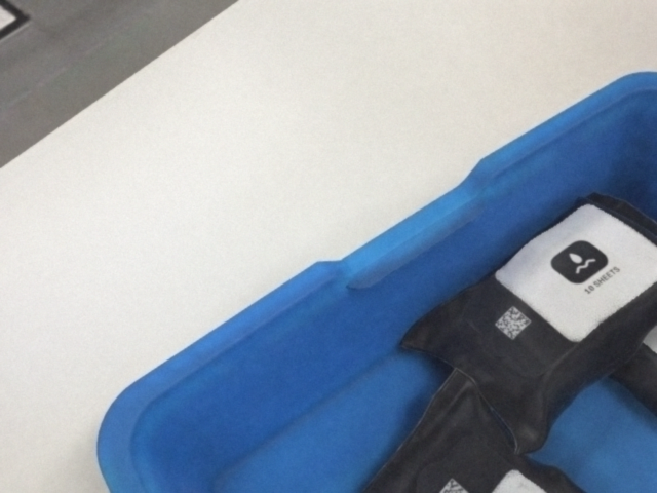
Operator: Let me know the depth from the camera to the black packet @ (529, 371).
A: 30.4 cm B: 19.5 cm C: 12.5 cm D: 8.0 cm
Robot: A
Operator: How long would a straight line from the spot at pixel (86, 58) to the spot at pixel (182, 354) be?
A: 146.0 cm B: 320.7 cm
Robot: A
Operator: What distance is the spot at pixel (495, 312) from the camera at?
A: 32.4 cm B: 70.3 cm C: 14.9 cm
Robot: A
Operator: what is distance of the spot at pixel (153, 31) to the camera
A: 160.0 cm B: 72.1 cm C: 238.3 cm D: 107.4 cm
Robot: A
